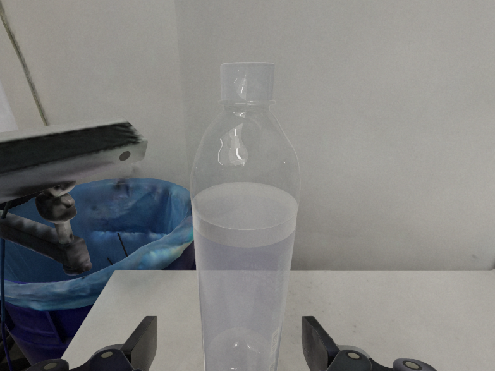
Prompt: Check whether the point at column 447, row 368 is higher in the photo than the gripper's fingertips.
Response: nope

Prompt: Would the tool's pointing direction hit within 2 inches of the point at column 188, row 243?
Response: nope

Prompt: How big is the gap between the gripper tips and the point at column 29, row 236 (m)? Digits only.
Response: 0.252

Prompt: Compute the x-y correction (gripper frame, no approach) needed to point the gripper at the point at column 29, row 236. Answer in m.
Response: left: 0.221, then up: 0.043

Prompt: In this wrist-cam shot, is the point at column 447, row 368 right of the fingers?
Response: yep

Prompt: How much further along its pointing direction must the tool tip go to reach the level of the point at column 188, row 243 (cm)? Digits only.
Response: 42.3

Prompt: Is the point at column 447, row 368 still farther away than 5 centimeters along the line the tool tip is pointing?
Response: yep

